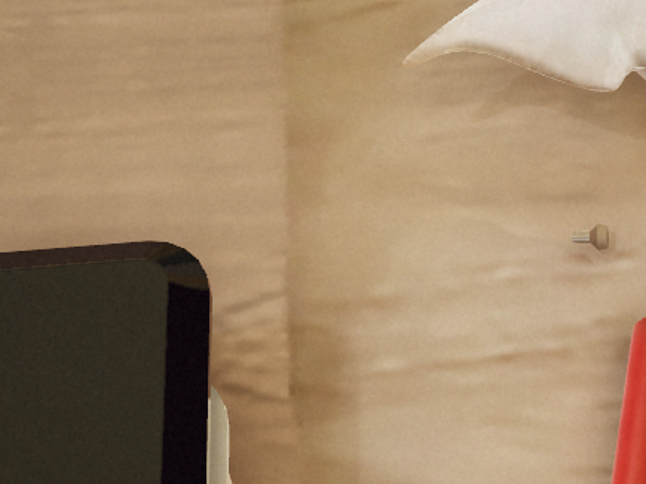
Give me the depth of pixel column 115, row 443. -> 16.1 centimeters
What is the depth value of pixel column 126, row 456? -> 16.0 centimeters
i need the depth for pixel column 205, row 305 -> 17.3 centimeters
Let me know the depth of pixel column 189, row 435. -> 16.3 centimeters
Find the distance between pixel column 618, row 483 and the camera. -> 17.6 centimeters
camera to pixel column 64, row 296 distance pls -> 17.2 centimeters
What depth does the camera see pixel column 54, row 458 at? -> 16.1 centimeters
